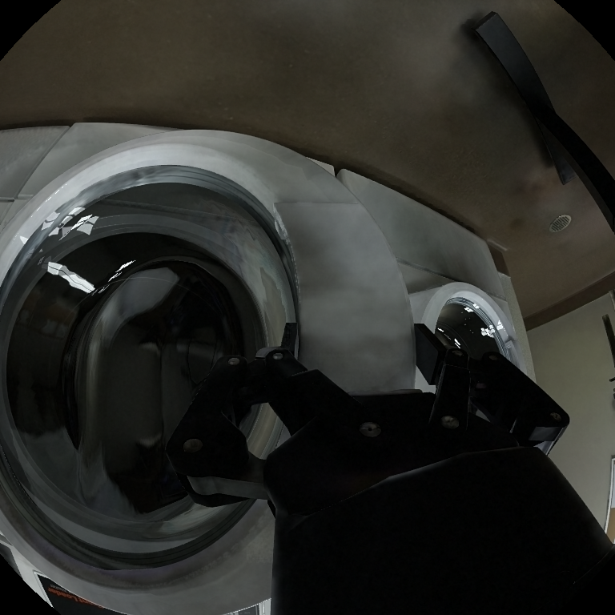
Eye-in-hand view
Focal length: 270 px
<question>So which is further, pixel x=223, y=557 or pixel x=283, y=113?</question>
<answer>Pixel x=283, y=113.</answer>
<question>the depth at pixel x=207, y=26? [cm]</question>
<answer>29.7 centimeters.</answer>
<question>What's the camera depth reading for pixel x=318, y=245? [cm]</question>
<answer>17.1 centimeters.</answer>
<question>How far back from the lens is pixel x=303, y=295? [cm]</question>
<answer>15.4 centimeters.</answer>
<question>How far is pixel x=98, y=179 from me, looking through this camera? [cm]</question>
<answer>24.3 centimeters.</answer>
<question>How far off is pixel x=407, y=94 from whoever took this picture? [cm]</question>
<answer>46.3 centimeters.</answer>
